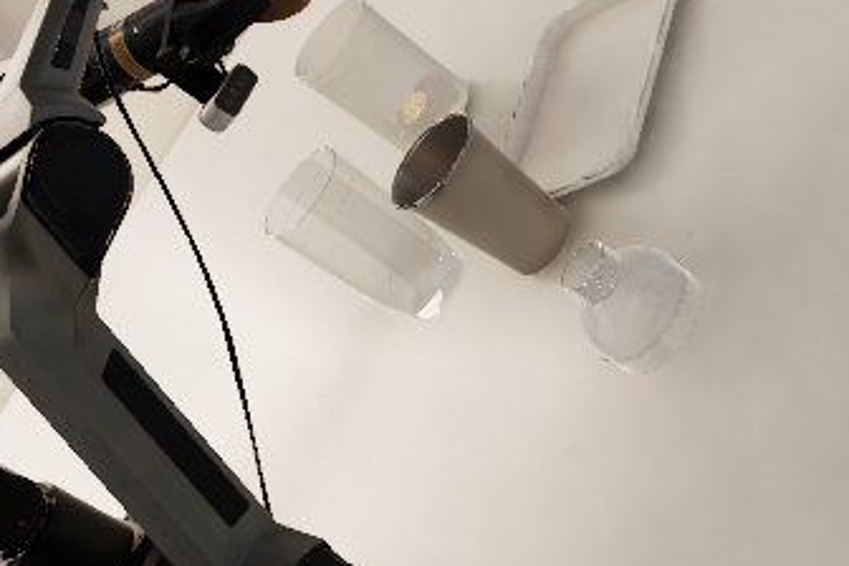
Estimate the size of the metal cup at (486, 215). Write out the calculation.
Physical span ≈ 14.2 cm
Endpoints: (414, 143), (541, 270)
Span in pixels = √((541 − 414)² + (270 − 143)²) = 180 px
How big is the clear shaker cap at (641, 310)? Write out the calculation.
Physical span ≈ 9.5 cm
Endpoints: (563, 271), (689, 334)
Span in pixels = √((689 − 563)² + (334 − 271)²) = 141 px
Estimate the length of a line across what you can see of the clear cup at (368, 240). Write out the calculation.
Physical span ≈ 17.0 cm
Endpoints: (285, 181), (452, 300)
Span in pixels = √((452 − 285)² + (300 − 181)²) = 205 px
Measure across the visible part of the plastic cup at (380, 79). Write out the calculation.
Physical span ≈ 9.2 cm
Endpoints: (351, 116), (412, 40)
Span in pixels = √((412 − 351)² + (116 − 40)²) = 97 px
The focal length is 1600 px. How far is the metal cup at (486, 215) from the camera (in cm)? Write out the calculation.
Distance = focal length × physical span ÷ span in pixels = 1600 × 14.2 ÷ 180 = 126.2 cm
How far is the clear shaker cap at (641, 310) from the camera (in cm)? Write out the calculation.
Distance = focal length × physical span ÷ span in pixels = 1600 × 9.5 ÷ 141 = 107.8 cm
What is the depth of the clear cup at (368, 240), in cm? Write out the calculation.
Distance = focal length × physical span ÷ span in pixels = 1600 × 17.0 ÷ 205 = 132.7 cm
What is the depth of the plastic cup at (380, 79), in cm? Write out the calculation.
Distance = focal length × physical span ÷ span in pixels = 1600 × 9.2 ÷ 97 = 151.8 cm
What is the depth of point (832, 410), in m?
0.933
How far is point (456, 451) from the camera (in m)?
1.193
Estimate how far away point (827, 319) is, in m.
0.984
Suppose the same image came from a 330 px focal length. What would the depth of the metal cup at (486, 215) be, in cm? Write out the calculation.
Distance = focal length × physical span ÷ span in pixels = 330 × 14.2 ÷ 180 = 26.0 cm
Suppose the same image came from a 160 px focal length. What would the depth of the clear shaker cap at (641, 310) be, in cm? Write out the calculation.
Distance = focal length × physical span ÷ span in pixels = 160 × 9.5 ÷ 141 = 10.8 cm
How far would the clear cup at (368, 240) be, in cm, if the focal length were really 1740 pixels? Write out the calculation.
Distance = focal length × physical span ÷ span in pixels = 1740 × 17.0 ÷ 205 = 144.3 cm
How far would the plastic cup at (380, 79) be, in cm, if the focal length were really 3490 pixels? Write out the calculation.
Distance = focal length × physical span ÷ span in pixels = 3490 × 9.2 ÷ 97 = 331.0 cm
